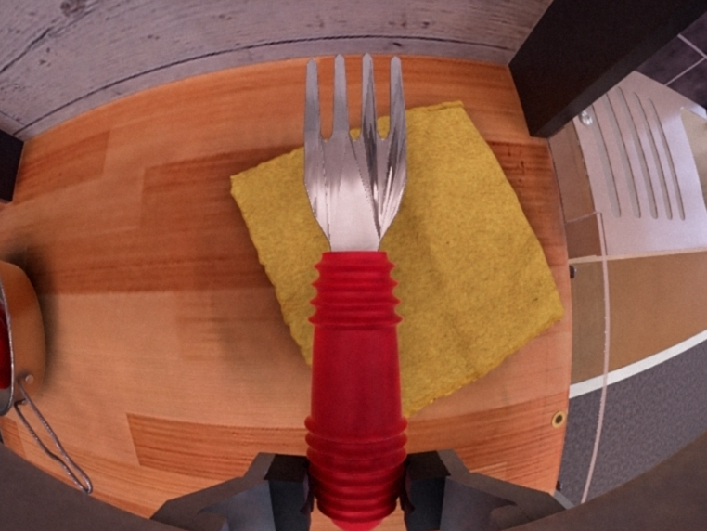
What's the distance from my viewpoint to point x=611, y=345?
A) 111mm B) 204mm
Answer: B
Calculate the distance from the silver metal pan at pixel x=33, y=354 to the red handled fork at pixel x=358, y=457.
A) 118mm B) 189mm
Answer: B
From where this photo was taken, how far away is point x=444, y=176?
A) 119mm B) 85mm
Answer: A
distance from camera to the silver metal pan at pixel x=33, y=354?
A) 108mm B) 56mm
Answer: A
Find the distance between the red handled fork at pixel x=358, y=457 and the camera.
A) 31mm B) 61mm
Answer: B
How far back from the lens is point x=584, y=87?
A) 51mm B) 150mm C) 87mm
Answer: C
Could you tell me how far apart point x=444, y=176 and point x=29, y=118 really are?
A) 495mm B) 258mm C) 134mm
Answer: B
